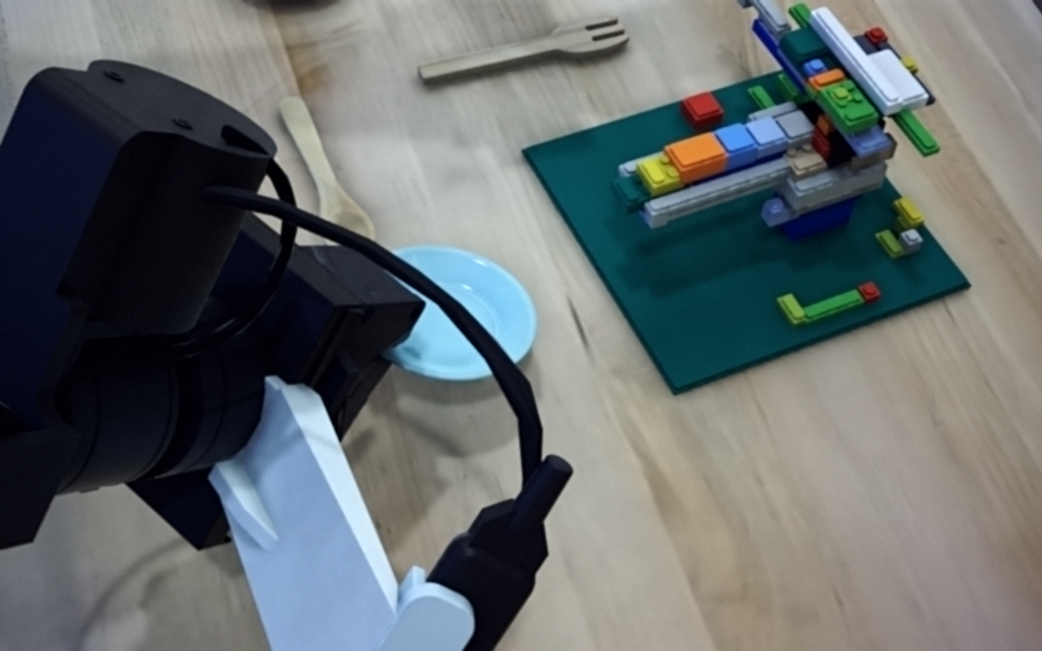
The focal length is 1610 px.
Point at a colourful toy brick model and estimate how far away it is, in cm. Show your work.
Location: (765, 193)
Edges: (610, 295), (932, 94)
Size in the image = sqrt((932 - 610)^2 + (295 - 94)^2) = 380 px
Actual size: about 16.8 cm
Distance from the camera = focal length * actual size / size in the image = 1610 * 16.8 / 380 = 71.2 cm
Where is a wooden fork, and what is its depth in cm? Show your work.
Location: (560, 44)
Edges: (421, 79), (624, 28)
Size in the image = sqrt((624 - 421)^2 + (79 - 28)^2) = 209 px
Actual size: about 11.3 cm
Distance from the camera = focal length * actual size / size in the image = 1610 * 11.3 / 209 = 87.0 cm
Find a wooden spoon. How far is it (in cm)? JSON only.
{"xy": [328, 184], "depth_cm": 77.2}
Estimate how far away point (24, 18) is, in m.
0.84
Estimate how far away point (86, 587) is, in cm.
64.3
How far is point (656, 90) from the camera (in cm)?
83.1
